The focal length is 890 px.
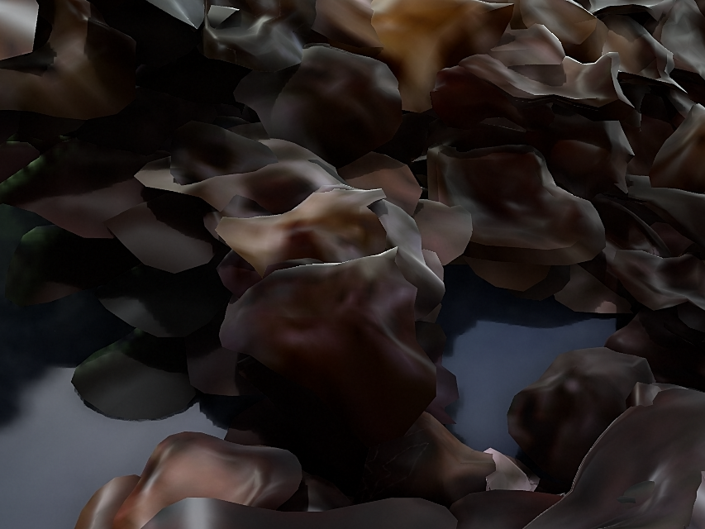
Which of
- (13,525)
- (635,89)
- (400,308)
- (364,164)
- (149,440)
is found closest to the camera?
(400,308)

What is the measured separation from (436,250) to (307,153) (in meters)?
0.049

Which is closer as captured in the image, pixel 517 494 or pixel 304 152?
pixel 517 494

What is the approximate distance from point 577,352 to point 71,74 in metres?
0.159

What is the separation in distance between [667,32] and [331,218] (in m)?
0.200

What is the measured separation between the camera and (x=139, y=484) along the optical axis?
0.197 metres

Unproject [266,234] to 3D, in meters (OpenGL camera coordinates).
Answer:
(-0.022, 0.008, -0.225)

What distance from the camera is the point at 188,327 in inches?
9.95

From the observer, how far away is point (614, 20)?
0.341 metres

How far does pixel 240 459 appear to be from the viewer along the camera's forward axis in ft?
0.690

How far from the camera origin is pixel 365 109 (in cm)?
26.2

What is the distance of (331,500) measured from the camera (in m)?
0.224

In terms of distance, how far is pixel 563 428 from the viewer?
24.3 cm

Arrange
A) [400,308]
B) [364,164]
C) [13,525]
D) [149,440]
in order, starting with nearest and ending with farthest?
[400,308] < [13,525] < [149,440] < [364,164]

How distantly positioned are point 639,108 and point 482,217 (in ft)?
0.304

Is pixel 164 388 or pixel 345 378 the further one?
pixel 164 388

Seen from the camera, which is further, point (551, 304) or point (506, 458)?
point (551, 304)

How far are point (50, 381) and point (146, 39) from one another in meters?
0.103

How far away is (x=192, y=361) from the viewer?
25.5cm

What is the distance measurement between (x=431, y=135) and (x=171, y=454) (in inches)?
6.08

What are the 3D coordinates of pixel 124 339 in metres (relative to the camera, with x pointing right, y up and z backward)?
(-0.070, -0.023, -0.276)

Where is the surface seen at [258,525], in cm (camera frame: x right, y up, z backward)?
(-2.0, -5.5, -18.7)

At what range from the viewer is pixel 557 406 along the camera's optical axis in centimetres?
24.3
